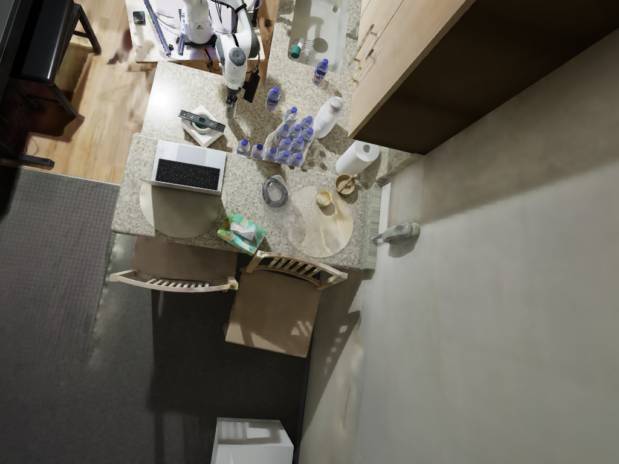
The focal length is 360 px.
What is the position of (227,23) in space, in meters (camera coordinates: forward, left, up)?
(2.139, 0.481, 1.224)

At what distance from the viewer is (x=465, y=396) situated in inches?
41.08

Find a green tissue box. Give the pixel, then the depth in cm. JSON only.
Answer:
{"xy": [230, 237], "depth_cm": 162.1}

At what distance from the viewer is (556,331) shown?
0.808 m

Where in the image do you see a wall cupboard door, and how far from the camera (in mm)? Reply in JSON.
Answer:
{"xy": [372, 92], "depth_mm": 1238}

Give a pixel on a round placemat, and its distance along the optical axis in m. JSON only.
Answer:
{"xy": [178, 209], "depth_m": 1.673}

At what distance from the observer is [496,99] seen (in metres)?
1.081

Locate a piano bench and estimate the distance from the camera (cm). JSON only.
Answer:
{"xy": [52, 32], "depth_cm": 214.1}

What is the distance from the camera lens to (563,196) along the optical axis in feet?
2.784

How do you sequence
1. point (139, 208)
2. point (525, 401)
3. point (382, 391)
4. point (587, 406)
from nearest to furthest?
1. point (587, 406)
2. point (525, 401)
3. point (382, 391)
4. point (139, 208)

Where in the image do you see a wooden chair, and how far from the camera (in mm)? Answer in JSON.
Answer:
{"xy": [280, 320], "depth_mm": 2002}

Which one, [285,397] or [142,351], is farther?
[285,397]

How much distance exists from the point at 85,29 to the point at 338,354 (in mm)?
2657

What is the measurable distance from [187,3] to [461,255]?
1.704 metres

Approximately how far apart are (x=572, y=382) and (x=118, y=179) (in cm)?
268.2

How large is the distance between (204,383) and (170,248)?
42.99 inches

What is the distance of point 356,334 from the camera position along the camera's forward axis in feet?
6.093

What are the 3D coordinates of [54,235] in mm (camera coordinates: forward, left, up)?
(2385, 1673, -22)

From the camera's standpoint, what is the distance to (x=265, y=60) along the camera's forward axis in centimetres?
299.0

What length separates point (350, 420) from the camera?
1754mm

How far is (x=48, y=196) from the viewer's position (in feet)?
7.920

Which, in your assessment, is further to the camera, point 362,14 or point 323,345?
point 323,345
